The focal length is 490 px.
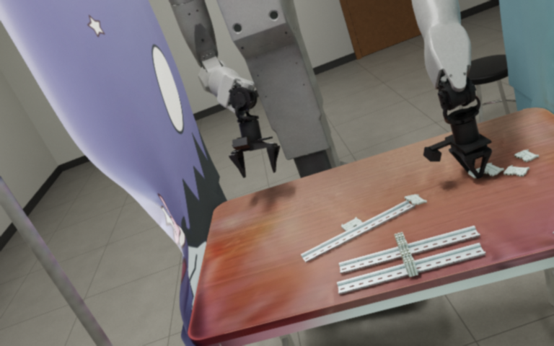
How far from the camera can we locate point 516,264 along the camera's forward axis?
3.028 feet

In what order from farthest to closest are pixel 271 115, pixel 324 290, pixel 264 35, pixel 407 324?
pixel 407 324, pixel 271 115, pixel 264 35, pixel 324 290

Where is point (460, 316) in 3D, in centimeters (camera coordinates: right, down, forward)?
(67.2, 52.4, 179.9)

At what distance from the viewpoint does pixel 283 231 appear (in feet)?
4.241

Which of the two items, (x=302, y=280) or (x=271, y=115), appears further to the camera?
(x=271, y=115)

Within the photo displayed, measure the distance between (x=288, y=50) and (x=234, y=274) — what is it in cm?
76.9

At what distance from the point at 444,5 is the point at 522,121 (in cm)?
43.4

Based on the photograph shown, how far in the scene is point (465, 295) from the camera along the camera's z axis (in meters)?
1.878

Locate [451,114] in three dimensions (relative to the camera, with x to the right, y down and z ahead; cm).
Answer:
(41.3, -13.9, 116.2)

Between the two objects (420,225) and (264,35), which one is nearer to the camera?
(420,225)

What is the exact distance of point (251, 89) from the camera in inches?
54.37

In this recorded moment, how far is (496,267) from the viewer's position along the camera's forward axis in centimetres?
92.7

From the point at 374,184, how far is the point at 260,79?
560mm

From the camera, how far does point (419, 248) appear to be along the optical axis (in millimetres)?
1036

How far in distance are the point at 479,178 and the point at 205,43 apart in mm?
1025

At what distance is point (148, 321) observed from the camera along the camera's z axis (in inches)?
96.42

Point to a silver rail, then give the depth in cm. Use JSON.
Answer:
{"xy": [467, 231], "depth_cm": 102.8}

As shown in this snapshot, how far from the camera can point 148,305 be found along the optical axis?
2.573m
